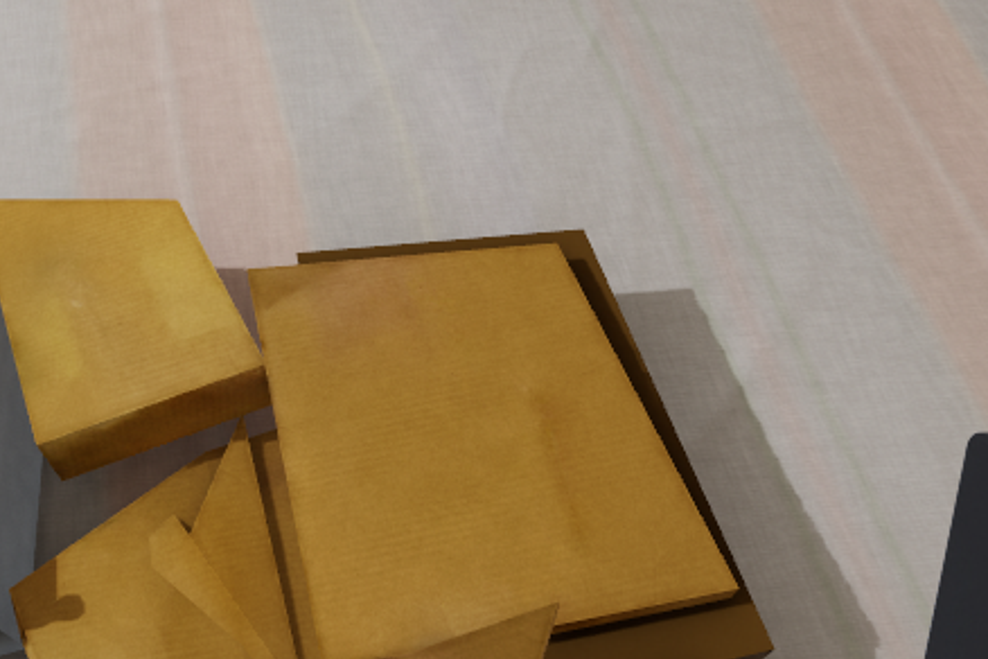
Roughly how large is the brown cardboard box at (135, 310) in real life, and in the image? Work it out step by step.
True size ≈ 11.5 cm
Edge pixels: (11, 342), (225, 288)
Size in pixels = sqrt((225 - 11)^2 + (342 - 288)^2) = 221 px
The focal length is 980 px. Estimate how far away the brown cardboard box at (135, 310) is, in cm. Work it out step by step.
Distance = focal length * true size / size in pixels = 980 * 11.5 / 221 = 51.0 cm
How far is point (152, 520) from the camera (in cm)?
51.9
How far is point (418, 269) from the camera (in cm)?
53.5
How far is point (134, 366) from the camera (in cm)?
51.1
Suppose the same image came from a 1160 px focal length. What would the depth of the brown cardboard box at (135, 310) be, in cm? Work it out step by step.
Distance = focal length * true size / size in pixels = 1160 * 11.5 / 221 = 60.4 cm
